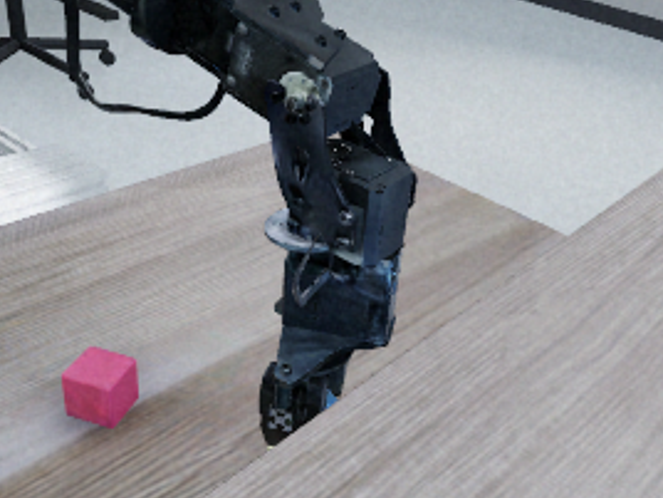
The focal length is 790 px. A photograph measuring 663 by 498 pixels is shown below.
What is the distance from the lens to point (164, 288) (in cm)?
55.8

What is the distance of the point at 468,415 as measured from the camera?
0.893 feet

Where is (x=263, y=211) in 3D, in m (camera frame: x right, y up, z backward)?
(-0.056, 0.030, -0.667)

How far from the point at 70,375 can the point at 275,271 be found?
7.68 inches

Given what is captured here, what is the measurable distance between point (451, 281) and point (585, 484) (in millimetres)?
353

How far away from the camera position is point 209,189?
2.273 feet

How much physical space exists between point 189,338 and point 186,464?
0.11 metres

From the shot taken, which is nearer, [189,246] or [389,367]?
[389,367]

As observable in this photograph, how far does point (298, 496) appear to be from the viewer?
23.5 centimetres

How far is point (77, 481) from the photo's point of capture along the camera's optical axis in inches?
15.89

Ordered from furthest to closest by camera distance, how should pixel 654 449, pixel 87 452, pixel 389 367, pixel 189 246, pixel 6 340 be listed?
pixel 189 246 > pixel 6 340 > pixel 87 452 > pixel 389 367 > pixel 654 449

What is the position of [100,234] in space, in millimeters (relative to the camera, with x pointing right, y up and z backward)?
(-175, 10, -614)

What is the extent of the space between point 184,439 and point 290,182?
192mm

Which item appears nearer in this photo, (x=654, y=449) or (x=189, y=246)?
(x=654, y=449)

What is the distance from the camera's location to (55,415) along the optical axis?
0.44 meters

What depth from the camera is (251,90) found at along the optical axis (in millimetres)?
308

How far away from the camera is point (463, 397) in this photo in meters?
0.28
